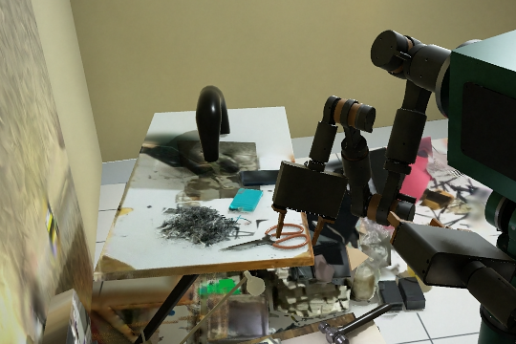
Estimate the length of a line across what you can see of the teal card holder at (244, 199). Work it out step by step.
Actual size ≈ 7.1 cm
Edge pixels: (233, 199), (258, 202)
Size in pixels = √((258 - 233)² + (202 - 199)²) = 25 px
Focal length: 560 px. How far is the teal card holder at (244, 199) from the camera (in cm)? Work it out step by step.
Distance = focal length × actual size / size in pixels = 560 × 7.1 / 25 = 159.0 cm
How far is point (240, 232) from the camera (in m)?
1.389
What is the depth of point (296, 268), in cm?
211.8
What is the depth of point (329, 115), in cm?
112.1
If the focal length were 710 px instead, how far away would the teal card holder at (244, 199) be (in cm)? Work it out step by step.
Distance = focal length × actual size / size in pixels = 710 × 7.1 / 25 = 201.6 cm
